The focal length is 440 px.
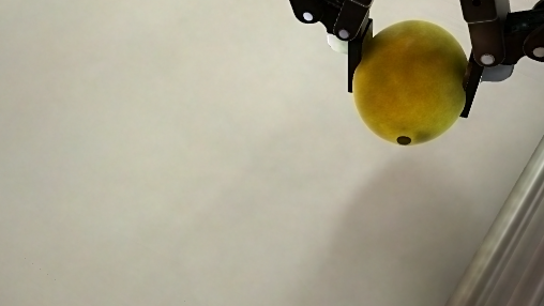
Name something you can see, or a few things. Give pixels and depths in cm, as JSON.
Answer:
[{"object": "yellow lemon", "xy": [406, 57], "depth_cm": 20.3}]

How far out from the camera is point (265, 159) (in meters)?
0.299

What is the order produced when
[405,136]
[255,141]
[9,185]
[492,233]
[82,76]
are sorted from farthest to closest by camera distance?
[82,76]
[9,185]
[255,141]
[492,233]
[405,136]

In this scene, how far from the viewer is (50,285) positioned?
0.931 ft

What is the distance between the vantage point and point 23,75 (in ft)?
1.374

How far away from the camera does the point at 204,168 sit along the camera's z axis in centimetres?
30.7

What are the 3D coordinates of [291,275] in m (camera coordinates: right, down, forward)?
(0.011, 0.070, 0.250)

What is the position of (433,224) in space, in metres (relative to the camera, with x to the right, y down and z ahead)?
(0.091, 0.040, 0.248)

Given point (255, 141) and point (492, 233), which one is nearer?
point (492, 233)

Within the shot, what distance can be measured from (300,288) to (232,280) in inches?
1.59

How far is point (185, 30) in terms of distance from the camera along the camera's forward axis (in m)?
0.398

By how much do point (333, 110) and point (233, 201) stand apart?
9.4cm

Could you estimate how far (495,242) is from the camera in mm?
231

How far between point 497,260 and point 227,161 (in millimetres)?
174

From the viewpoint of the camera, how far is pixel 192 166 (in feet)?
1.018

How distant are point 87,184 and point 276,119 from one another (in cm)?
14.8

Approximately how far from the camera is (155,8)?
429mm

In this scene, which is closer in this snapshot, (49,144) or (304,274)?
(304,274)
